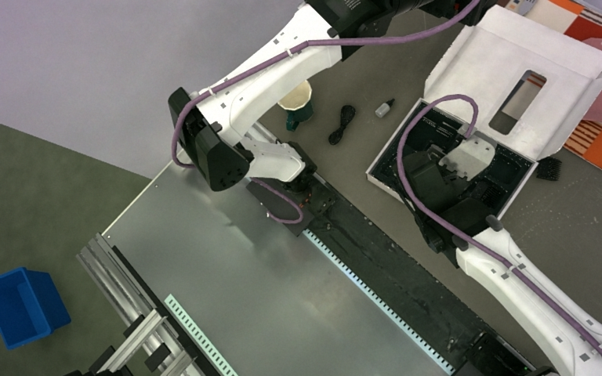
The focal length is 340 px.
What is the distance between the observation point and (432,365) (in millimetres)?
702

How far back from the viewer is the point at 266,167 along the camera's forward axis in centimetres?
56.5

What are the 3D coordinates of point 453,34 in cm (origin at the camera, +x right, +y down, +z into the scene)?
(37.7, -37.9, 83.3)

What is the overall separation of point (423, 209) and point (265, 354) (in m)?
0.540

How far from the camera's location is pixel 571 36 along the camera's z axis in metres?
0.776

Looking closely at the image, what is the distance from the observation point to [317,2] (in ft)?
1.280

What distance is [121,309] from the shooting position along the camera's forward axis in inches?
33.79

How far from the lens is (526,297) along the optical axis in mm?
356

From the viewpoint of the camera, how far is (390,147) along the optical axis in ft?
2.459

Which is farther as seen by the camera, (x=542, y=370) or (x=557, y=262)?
(x=557, y=262)

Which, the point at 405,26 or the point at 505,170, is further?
the point at 405,26

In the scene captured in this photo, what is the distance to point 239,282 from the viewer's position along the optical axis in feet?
2.664

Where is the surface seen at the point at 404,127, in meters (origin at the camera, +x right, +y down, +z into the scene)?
(0.238, -0.140, 0.777)

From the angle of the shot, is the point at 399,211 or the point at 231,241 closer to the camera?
the point at 399,211

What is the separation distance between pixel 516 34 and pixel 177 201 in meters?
0.889

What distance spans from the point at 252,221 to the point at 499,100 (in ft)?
2.028

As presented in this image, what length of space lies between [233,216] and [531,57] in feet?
2.502
